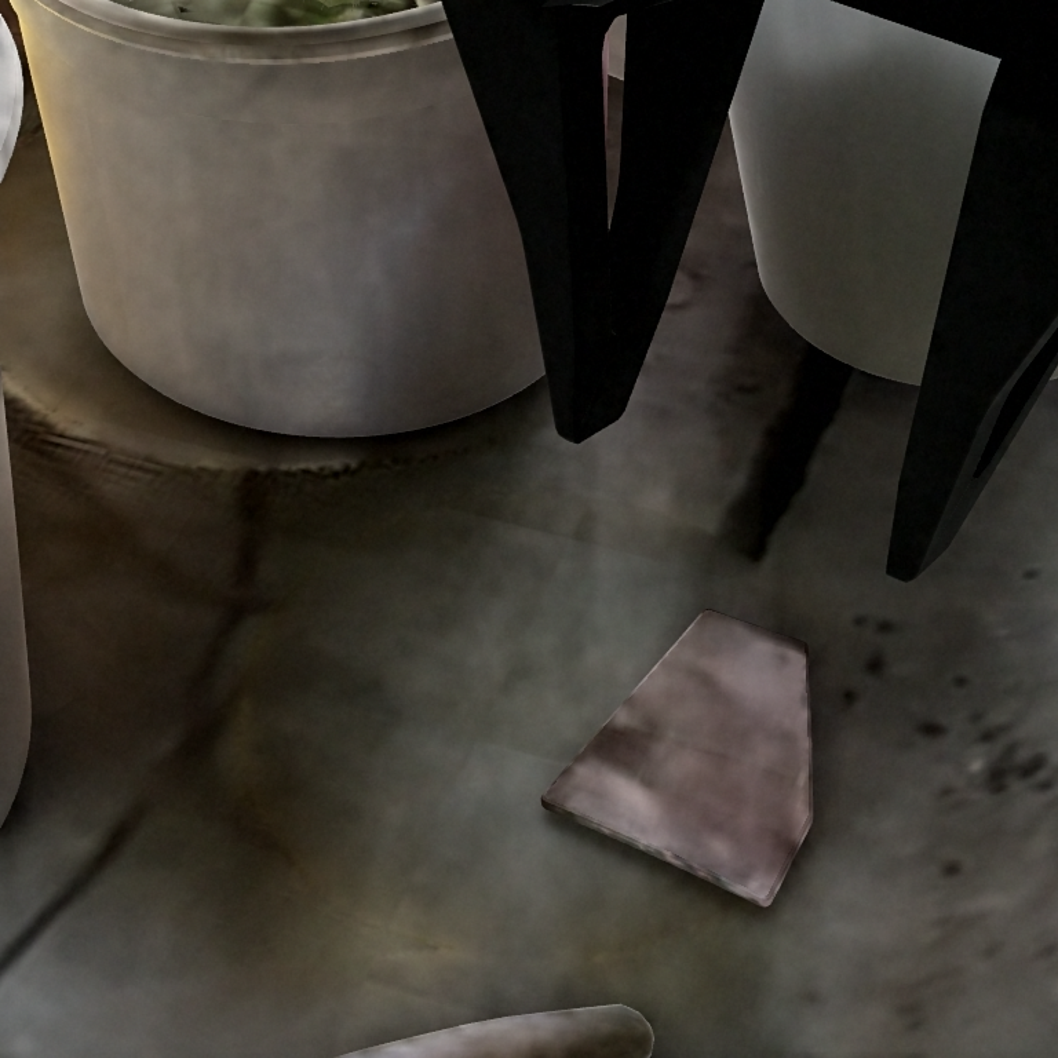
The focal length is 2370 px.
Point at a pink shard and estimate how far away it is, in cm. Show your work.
Pixel: (637, 783)
Edges: (622, 702), (812, 787)
Size in the image = sqrt((812 - 622)^2 + (787 - 702)^2) = 208 px
Actual size: about 3.1 cm
Depth = focal length * actual size / size in the image = 2370 * 3.1 / 208 = 35.3 cm
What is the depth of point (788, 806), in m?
0.340
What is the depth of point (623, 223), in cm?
31.6
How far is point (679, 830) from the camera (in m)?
0.335
